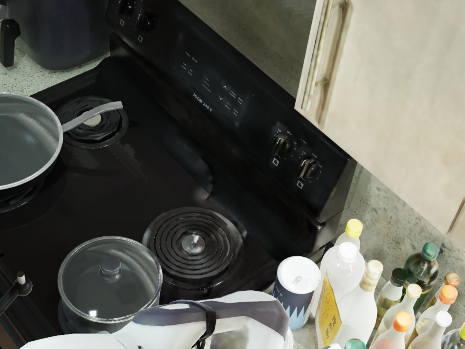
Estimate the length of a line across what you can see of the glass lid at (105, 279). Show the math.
Real size ≈ 19.4 cm
Opposite edges: (57, 279), (162, 279)
Size in pixels = 162 - 57 = 105 px
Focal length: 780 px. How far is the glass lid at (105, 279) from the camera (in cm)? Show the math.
Depth = focal length × real size / size in pixels = 780 × 19.4 / 105 = 144.1 cm
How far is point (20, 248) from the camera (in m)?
1.61
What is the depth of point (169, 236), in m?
1.66
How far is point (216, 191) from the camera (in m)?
1.76
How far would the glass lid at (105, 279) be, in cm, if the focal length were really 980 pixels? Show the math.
Depth = focal length × real size / size in pixels = 980 × 19.4 / 105 = 181.1 cm
